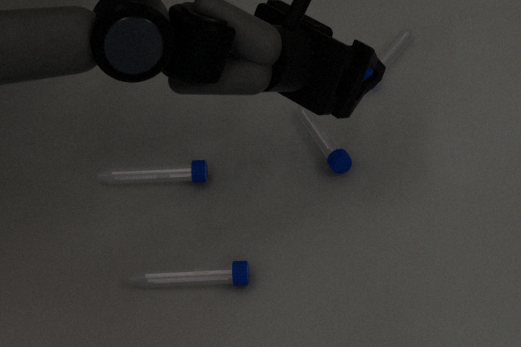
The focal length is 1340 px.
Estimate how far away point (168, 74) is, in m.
1.07
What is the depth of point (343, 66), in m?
1.13
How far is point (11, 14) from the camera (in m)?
1.02
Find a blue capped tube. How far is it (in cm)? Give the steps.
Location: (222, 274)
Opposite edges: (128, 280), (232, 274)
Size in pixels = sqrt((232 - 128)^2 + (280 - 274)^2) = 104 px
Actual size: about 9.0 cm
Distance from the camera = focal length * actual size / size in pixels = 1340 * 9.0 / 104 = 116.0 cm
